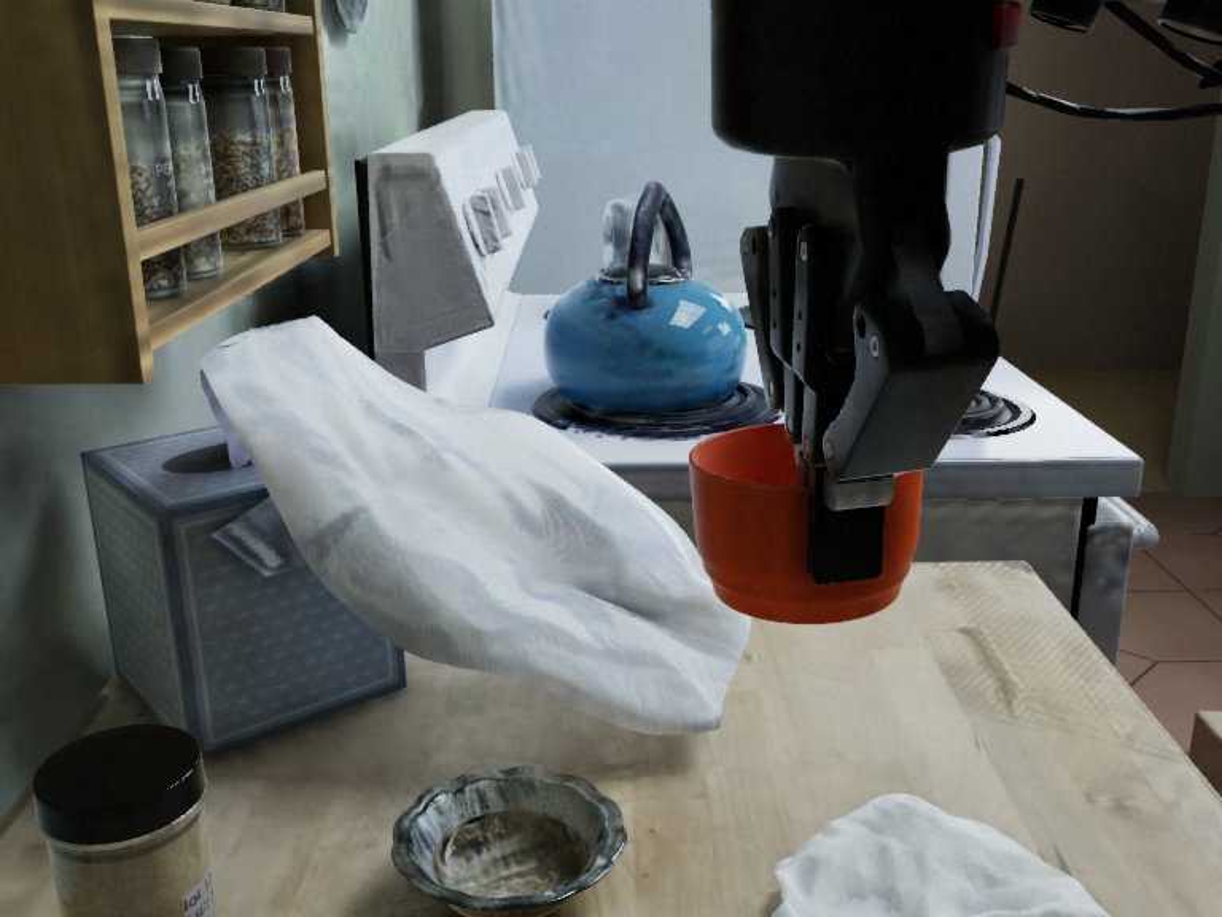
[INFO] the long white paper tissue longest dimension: 28 centimetres
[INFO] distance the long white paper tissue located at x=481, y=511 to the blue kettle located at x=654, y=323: 51 centimetres
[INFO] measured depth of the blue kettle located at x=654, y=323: 105 centimetres
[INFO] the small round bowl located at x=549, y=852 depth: 49 centimetres
